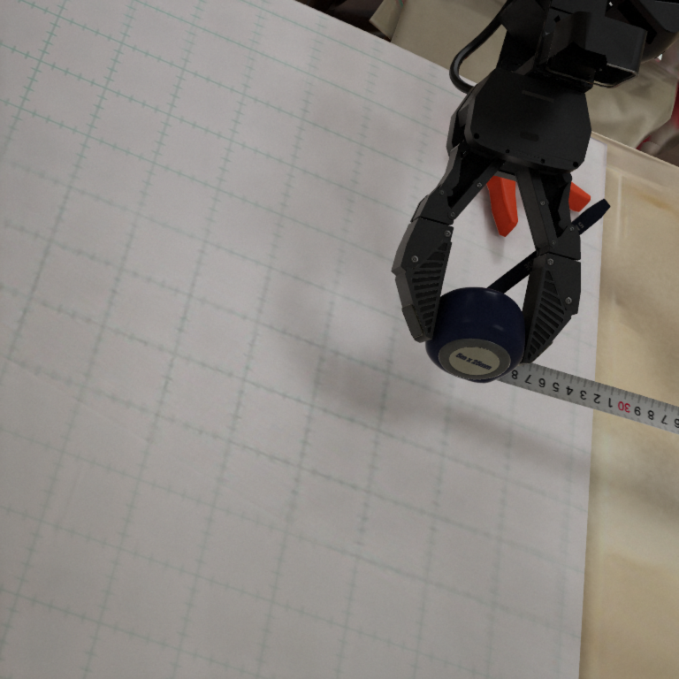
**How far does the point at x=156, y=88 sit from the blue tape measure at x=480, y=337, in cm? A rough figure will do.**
The point at x=156, y=88 lies at a distance from the blue tape measure at x=480, y=337 of about 33 cm.

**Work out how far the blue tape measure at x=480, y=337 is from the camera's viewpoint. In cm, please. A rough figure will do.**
The distance from the camera to the blue tape measure at x=480, y=337 is 96 cm.

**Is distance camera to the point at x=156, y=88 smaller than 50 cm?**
nope

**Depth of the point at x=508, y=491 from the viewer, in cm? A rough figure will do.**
The distance from the camera to the point at x=508, y=491 comes out to 105 cm.

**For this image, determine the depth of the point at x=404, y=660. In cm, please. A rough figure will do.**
The camera sees the point at x=404, y=660 at a depth of 94 cm.

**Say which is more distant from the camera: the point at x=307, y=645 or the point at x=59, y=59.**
In terms of distance to the camera, between the point at x=307, y=645 and the point at x=59, y=59 the larger belongs to the point at x=59, y=59.

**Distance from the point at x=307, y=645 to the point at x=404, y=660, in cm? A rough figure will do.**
Straight-line distance, the point at x=404, y=660 to the point at x=307, y=645: 6 cm.

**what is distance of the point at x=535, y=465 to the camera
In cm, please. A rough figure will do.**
By my estimate, the point at x=535, y=465 is 107 cm from the camera.

